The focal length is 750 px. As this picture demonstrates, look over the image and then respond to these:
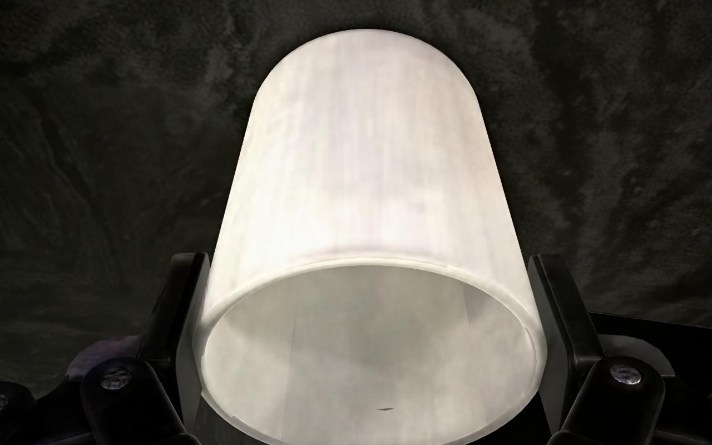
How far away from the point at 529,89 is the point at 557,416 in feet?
0.321

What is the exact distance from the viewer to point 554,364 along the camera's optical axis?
0.141 metres

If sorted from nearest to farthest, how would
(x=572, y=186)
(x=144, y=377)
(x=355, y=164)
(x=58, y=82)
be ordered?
(x=144, y=377), (x=355, y=164), (x=58, y=82), (x=572, y=186)

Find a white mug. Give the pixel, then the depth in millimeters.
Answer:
(329,317), 199 millimeters

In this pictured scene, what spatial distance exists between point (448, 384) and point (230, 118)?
0.309ft

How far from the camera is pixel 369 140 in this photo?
151 mm

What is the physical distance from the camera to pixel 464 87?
18.7 cm

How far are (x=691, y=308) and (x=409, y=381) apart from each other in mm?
138

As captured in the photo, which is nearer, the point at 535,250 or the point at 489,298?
the point at 489,298

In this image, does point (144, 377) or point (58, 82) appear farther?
point (58, 82)

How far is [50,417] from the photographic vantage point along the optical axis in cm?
12.1

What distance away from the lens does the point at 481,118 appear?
0.615 feet

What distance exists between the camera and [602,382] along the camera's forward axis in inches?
4.74

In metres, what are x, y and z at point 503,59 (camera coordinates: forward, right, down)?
(0.198, 0.039, -0.043)

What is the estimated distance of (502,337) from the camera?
0.557 ft

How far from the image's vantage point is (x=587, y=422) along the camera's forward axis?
11.2cm

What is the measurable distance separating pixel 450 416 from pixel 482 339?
0.77 inches

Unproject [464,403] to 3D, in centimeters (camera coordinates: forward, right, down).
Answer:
(17.4, 2.5, 4.2)
